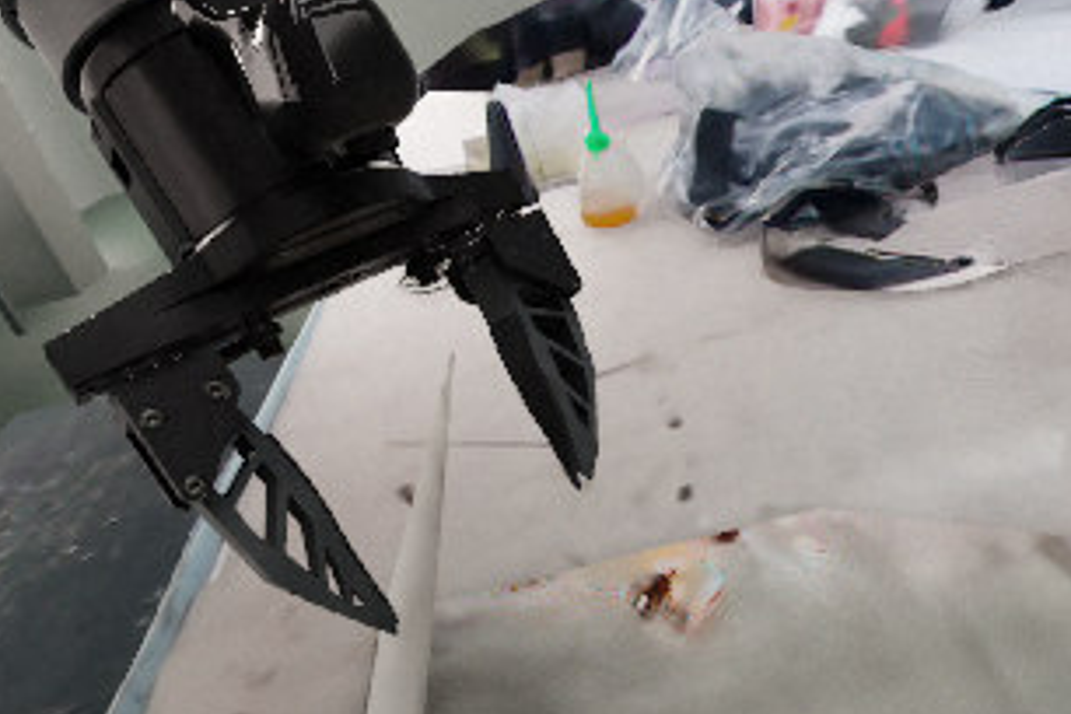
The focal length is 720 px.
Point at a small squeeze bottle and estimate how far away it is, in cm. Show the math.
Pixel: (603, 173)
Opposite edges: (612, 136), (612, 226)
Size in pixels = 226 - 136 = 90 px
Real size ≈ 9.4 cm
Depth = focal length · real size / size in pixels = 720 · 9.4 / 90 = 75.2 cm
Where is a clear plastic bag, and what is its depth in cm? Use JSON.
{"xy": [740, 110], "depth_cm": 82.2}
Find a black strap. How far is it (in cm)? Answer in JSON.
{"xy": [813, 271], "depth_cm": 56.9}
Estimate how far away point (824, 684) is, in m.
0.274
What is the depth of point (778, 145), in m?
0.766
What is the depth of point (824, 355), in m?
0.486
